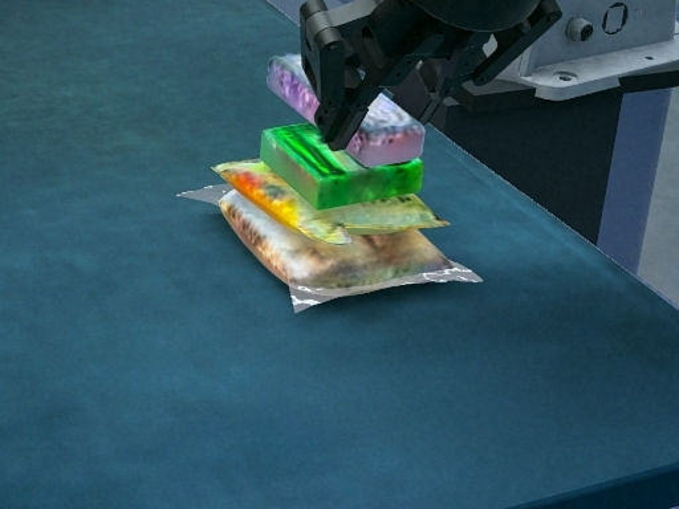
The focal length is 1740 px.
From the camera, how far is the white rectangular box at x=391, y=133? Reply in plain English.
About 85.0 centimeters from the camera.
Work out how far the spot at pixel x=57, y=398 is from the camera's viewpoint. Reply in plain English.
78.4 centimeters or so.
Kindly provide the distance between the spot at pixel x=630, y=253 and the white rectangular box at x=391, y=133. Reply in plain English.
My estimate is 77.5 centimeters.
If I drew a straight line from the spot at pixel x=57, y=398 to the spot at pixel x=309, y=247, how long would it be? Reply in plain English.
The distance is about 16.5 centimeters.
